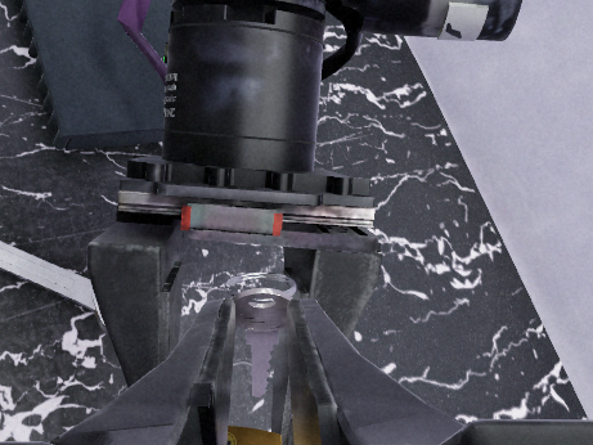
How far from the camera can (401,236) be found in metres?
0.541

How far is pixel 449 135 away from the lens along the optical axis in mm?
623

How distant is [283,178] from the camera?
0.688 feet

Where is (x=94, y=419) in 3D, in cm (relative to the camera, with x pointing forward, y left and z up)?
(8.2, 2.5, -2.4)

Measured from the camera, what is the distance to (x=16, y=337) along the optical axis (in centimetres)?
36.2

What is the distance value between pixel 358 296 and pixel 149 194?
71 mm

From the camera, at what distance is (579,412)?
56.9cm

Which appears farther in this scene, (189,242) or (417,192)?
(417,192)

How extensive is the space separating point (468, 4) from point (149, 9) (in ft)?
0.993

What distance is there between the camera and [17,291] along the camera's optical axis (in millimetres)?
371

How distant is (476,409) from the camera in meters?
0.512

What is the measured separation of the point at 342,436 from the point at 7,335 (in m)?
0.323

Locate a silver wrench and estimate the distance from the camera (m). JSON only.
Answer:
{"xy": [26, 264], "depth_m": 0.373}

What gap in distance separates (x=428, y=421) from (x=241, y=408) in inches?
13.71

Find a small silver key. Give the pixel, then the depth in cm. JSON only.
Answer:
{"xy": [259, 320], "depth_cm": 15.0}

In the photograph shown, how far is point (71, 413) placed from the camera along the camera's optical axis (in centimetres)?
36.2

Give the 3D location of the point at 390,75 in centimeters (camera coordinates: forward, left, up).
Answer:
(61.3, -8.7, 13.6)

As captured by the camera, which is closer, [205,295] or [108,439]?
[108,439]

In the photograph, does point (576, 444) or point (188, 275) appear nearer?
point (576, 444)
